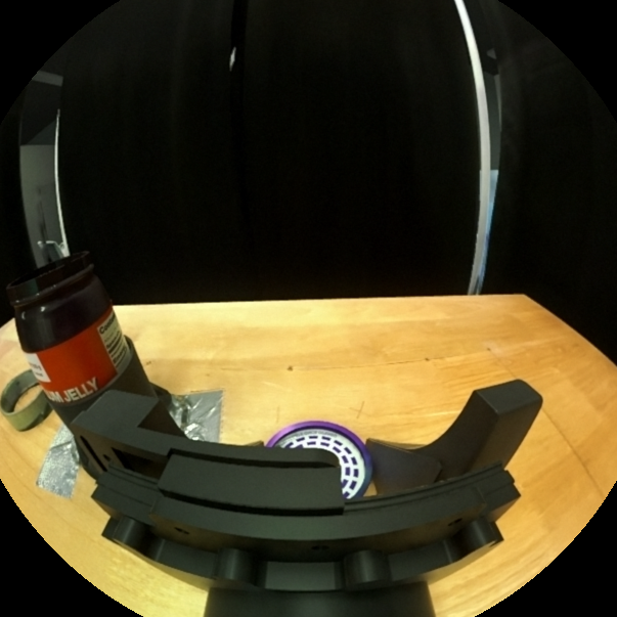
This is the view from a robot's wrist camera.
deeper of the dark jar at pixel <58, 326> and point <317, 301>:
point <317, 301>
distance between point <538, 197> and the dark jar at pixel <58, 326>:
68 cm
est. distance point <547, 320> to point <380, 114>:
55 cm
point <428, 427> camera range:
15 cm
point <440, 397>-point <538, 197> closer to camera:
point <440, 397>
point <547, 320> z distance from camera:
26 cm
